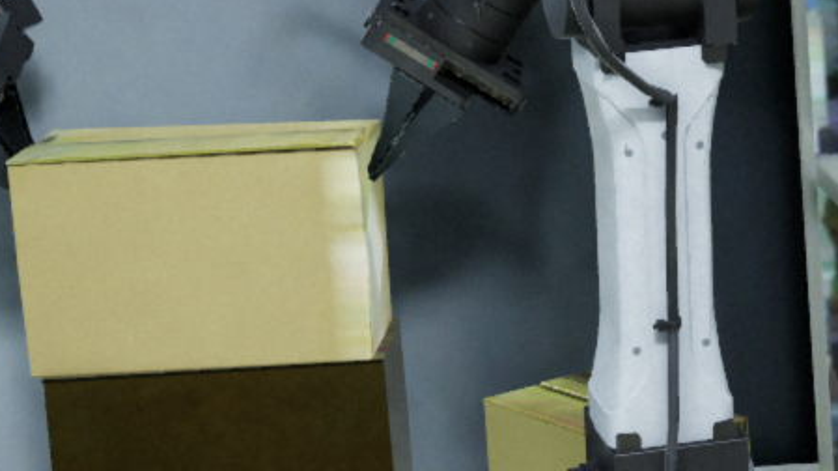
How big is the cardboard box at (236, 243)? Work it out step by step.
Real size ≈ 21.7 cm
Edge pixels: (17, 255), (386, 235)
Size in pixels = √((386 − 17)² + (255 − 235)²) = 370 px
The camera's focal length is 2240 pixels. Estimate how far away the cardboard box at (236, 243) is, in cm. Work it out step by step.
Distance from the camera = focal length × real size ÷ size in pixels = 2240 × 21.7 ÷ 370 = 131.4 cm
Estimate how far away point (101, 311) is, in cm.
131.3
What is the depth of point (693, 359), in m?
1.05
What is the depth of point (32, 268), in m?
1.31
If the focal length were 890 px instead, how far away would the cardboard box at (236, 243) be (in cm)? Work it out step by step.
Distance from the camera = focal length × real size ÷ size in pixels = 890 × 21.7 ÷ 370 = 52.2 cm
